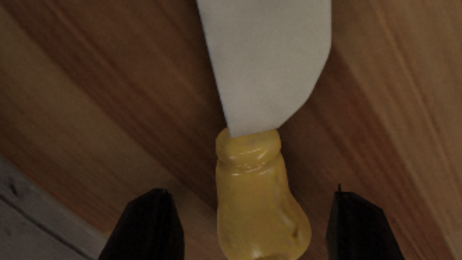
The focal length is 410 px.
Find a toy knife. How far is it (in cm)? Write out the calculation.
Position in the image: (284, 35)
Edge pixels: (201, 22), (331, 4)
Size in pixels = sqrt((331 - 201)^2 + (22 - 4)^2) = 131 px
Real size: about 2.5 cm
Depth = focal length * real size / size in pixels = 410 * 2.5 / 131 = 7.8 cm
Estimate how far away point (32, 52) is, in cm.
9.0
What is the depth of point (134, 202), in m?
0.097
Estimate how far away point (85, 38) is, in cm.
8.8
